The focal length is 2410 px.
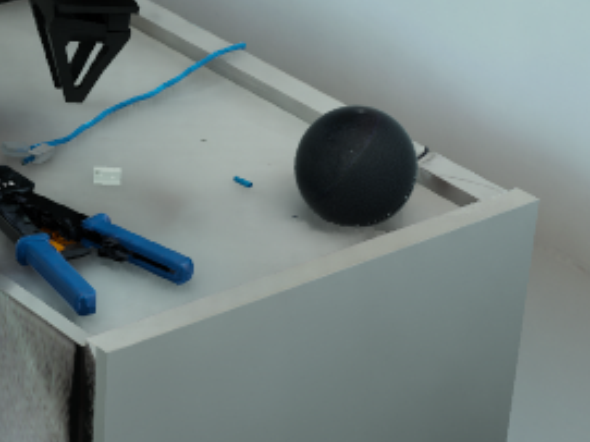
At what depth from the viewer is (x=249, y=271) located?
184.9 cm

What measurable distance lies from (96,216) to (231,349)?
0.175 meters

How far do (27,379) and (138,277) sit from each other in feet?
0.402

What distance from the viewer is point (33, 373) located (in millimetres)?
1759

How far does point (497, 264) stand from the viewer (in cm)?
194.0

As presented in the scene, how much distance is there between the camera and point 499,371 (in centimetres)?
200.0

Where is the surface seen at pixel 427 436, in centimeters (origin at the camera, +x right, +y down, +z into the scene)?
(10.8, 17.6, 196.9)

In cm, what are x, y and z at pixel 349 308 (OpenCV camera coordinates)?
(4.1, 6.6, 183.6)

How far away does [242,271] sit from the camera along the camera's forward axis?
1.849 metres

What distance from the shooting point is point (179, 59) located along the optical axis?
2.200 metres

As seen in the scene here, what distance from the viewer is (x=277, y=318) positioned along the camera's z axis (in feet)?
5.856

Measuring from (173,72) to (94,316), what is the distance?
0.454 metres

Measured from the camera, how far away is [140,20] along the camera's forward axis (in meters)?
2.248
